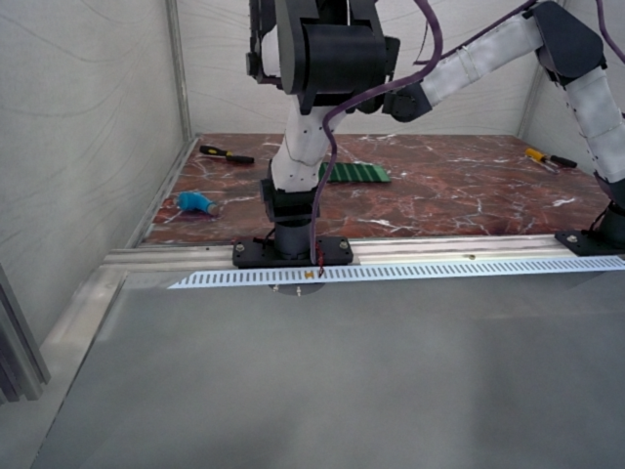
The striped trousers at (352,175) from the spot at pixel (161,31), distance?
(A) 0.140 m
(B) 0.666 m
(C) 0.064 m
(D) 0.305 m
(B) 0.666 m
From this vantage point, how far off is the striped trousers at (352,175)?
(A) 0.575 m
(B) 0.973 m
(B) 0.973 m
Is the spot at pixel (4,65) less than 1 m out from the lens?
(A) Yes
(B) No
(A) Yes
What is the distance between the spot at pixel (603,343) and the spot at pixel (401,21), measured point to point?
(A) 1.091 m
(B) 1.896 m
(A) 1.091 m
